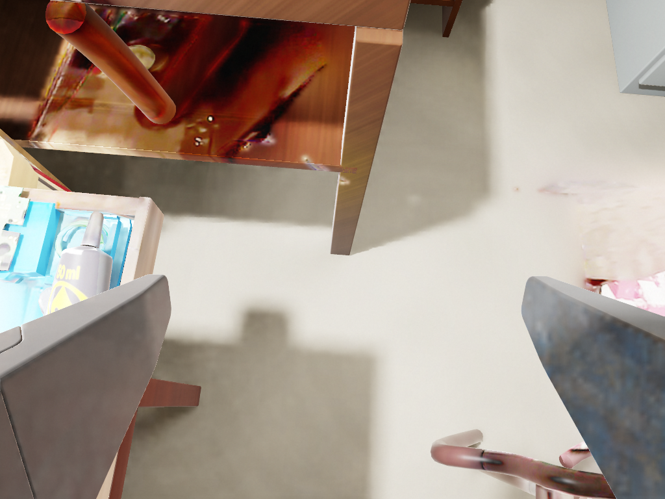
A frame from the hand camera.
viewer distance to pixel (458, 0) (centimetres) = 128.3
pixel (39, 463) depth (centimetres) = 6.6
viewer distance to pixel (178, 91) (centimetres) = 77.3
